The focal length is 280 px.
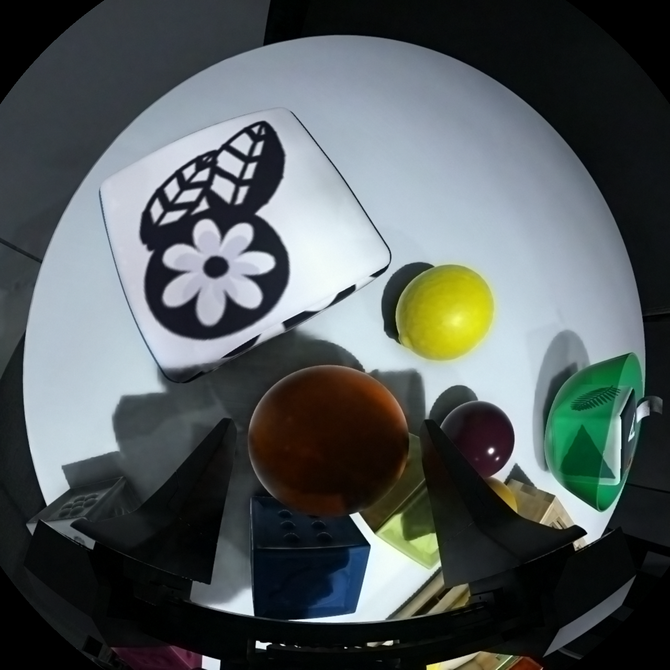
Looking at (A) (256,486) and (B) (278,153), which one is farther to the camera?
(A) (256,486)

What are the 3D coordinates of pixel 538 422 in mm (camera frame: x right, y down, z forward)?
(198, 85, 214)

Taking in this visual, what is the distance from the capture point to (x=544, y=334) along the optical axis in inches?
8.78

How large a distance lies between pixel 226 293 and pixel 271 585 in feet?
0.43

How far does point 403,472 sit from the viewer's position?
0.14 m

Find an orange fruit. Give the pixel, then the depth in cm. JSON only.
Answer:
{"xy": [321, 466], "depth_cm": 8.7}

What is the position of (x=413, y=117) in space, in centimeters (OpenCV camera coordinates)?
(7.4, -20.4, 20.1)

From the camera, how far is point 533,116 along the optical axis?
292 mm

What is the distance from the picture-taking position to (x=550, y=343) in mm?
226

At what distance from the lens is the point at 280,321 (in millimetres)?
77

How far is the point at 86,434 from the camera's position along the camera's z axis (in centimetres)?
11.5

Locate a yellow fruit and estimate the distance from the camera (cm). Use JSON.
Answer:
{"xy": [437, 320], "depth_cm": 13.0}

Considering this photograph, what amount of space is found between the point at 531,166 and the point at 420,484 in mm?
387

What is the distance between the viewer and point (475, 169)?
8.46 inches

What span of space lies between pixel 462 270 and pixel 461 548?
0.13 m

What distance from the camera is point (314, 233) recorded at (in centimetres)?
7.9

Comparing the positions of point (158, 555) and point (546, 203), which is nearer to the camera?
point (158, 555)

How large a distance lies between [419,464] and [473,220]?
195 mm

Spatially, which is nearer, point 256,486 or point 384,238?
point 256,486
